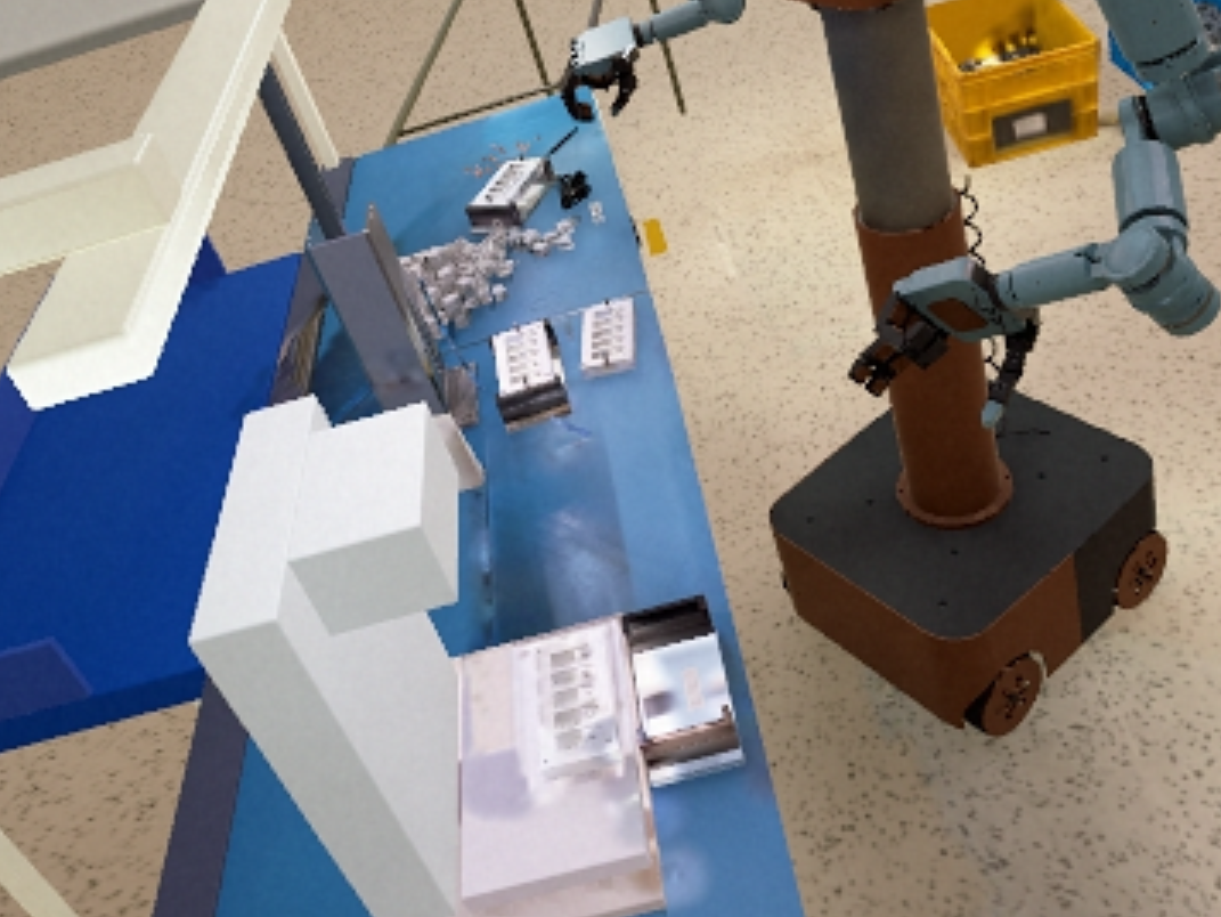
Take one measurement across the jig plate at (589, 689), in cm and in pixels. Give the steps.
Actual span ≈ 7.9 cm
Edge pixels: (536, 709), (615, 700)
Span in the image = sqrt((615 - 536)^2 + (709 - 700)^2) = 80 px
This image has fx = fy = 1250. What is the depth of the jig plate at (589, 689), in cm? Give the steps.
Distance = focal length * actual span / span in the image = 1250 * 7.9 / 80 = 123.4 cm
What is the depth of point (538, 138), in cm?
248.3
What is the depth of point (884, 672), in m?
2.12
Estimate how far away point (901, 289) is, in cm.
139.1
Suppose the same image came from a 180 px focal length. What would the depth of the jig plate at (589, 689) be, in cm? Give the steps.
Distance = focal length * actual span / span in the image = 180 * 7.9 / 80 = 17.8 cm
